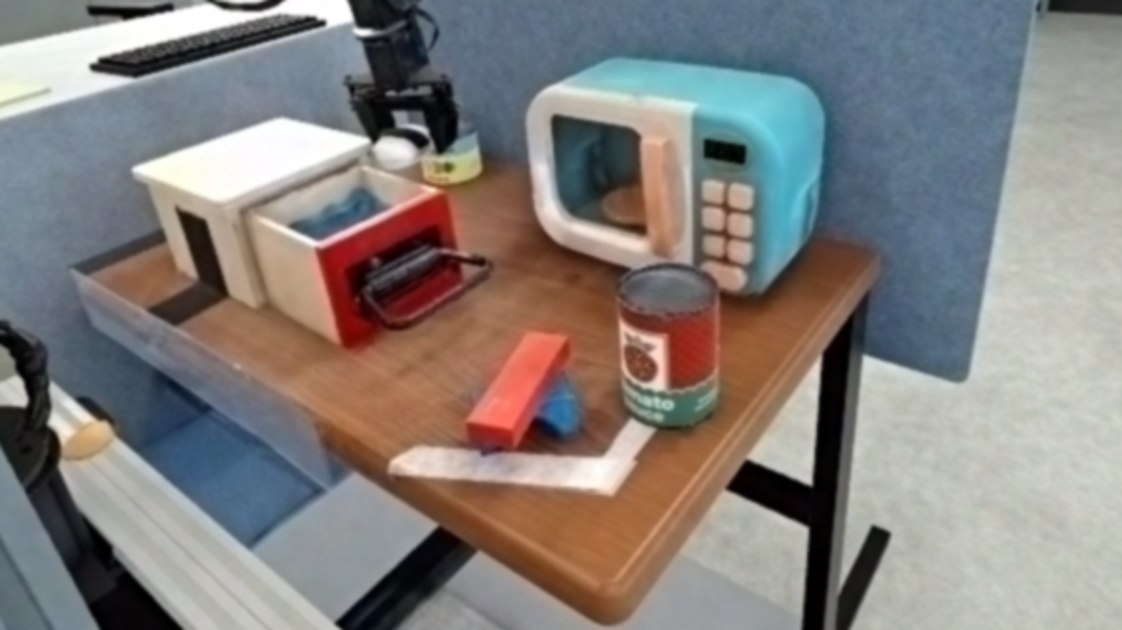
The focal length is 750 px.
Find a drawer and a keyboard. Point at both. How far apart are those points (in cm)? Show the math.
Drawer: pixel (390, 258), depth ≈ 55.9 cm
Keyboard: pixel (205, 44), depth ≈ 120.9 cm
Gap in the image plane ≈ 56.0 cm
Depth gap = 120.9 - 55.9 = 65.0 cm
Total distance = √(gap in the image plane² + depth gap²) = √(56.0² + 65.0²) = 85.8 cm
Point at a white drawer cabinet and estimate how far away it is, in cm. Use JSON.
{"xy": [289, 157], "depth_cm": 63.9}
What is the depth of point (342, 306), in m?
0.539
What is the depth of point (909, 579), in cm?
108.7
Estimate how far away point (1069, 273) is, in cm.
177.1
